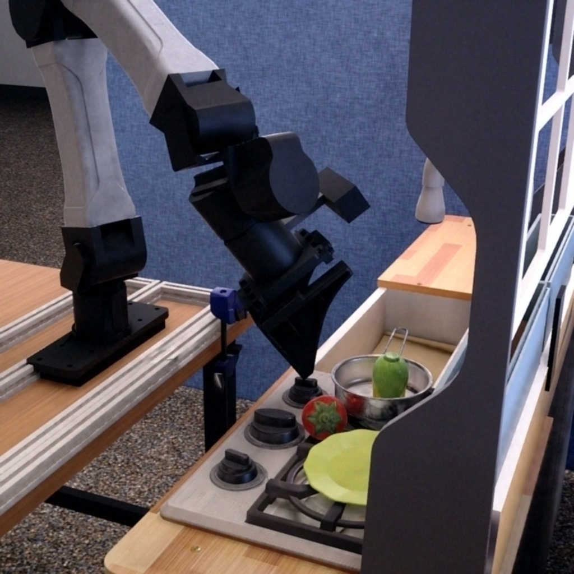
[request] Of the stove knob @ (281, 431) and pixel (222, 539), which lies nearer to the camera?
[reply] pixel (222, 539)
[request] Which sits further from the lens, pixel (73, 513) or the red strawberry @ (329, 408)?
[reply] pixel (73, 513)
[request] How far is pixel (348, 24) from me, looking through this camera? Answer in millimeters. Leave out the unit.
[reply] 1589
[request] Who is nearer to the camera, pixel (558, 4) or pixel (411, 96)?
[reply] pixel (411, 96)
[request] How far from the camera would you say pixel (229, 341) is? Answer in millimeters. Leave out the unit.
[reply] 1099
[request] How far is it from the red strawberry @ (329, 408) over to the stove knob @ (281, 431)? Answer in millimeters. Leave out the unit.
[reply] 55
